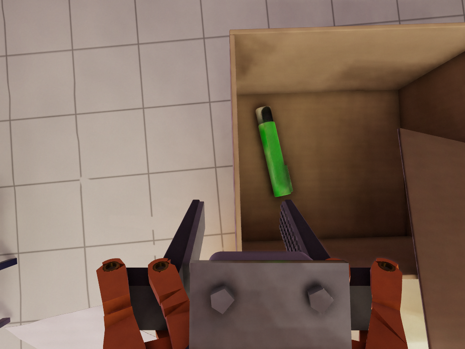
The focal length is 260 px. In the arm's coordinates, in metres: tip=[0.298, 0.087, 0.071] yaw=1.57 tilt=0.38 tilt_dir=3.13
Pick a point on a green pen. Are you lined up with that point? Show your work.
Green pen: pixel (280, 181)
Spot straight below the gripper: (237, 200)
Error right in the image ~ 0.052 m
Error up in the image ~ 0.024 m
Image right, in the arm's axes = (cos(yaw), sin(yaw)) = (cos(1.57), sin(1.57)) = (0.001, 1.000)
Image up, in the arm's axes = (-sin(yaw), cos(yaw)) = (-1.000, 0.001)
Move = error right * image right + error up * image up = 0.052 * (0.001, 1.000) + 0.024 * (-1.000, 0.001) = (-0.024, 0.052) m
Goal = tip + move = (0.298, 0.087) + (-0.024, 0.052) = (0.274, 0.139) m
Distance to move = sqrt((-0.024)**2 + 0.052**2) = 0.057 m
Lined up (within 0.02 m)? 0.057 >= 0.02, so no
